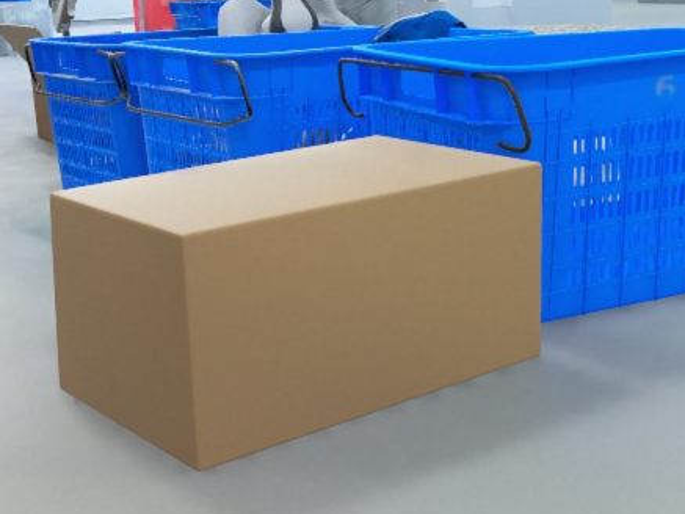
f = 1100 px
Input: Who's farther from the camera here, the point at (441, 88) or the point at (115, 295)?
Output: point at (441, 88)
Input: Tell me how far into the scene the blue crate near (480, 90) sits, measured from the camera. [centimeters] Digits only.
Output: 120.7
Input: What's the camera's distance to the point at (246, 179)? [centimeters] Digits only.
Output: 107.5
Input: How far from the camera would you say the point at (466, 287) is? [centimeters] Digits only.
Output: 107.4
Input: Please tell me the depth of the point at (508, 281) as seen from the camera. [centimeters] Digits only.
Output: 111.1
